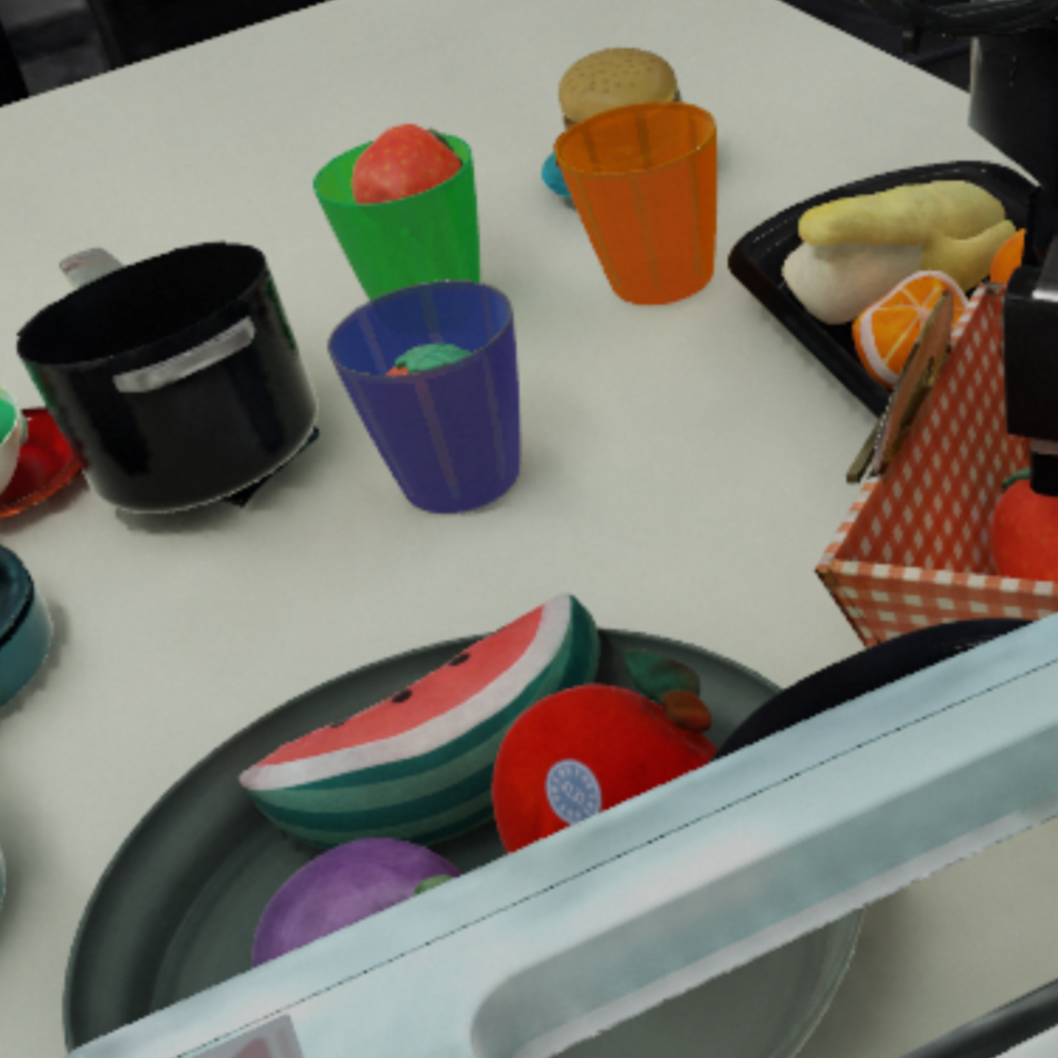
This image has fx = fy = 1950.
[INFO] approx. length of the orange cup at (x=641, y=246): 0.100 metres.
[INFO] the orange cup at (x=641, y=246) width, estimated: 0.069 metres.
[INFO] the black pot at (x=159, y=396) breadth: 0.108 metres.
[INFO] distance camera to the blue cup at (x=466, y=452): 0.812 metres.
